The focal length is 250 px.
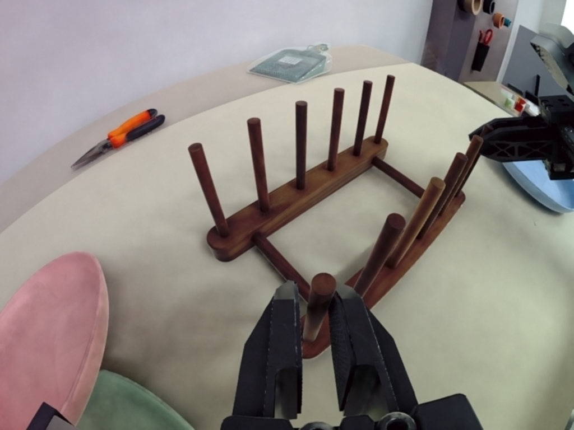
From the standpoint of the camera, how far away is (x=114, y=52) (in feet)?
1.100

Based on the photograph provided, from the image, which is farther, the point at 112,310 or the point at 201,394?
the point at 112,310

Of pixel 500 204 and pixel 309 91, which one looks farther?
pixel 309 91

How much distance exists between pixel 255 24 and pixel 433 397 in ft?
2.283

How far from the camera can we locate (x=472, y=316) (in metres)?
0.150

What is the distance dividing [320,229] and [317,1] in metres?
0.662

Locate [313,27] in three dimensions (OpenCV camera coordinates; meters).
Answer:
(0.072, -0.519, 0.561)

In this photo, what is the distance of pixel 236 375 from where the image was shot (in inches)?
5.32

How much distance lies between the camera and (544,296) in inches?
5.76

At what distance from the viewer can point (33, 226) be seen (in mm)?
211

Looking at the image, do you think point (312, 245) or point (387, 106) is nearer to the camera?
point (312, 245)

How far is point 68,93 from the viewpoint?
320 millimetres

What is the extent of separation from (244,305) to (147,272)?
0.287ft

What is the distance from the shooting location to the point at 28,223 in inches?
8.46

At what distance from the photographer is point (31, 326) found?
0.128 metres

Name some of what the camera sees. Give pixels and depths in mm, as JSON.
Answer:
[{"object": "wooden dish rack", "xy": [430, 216], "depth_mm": 155}]

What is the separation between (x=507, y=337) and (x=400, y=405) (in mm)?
189

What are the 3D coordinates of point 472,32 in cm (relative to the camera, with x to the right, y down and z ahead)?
(90.5, -88.8, 75.6)
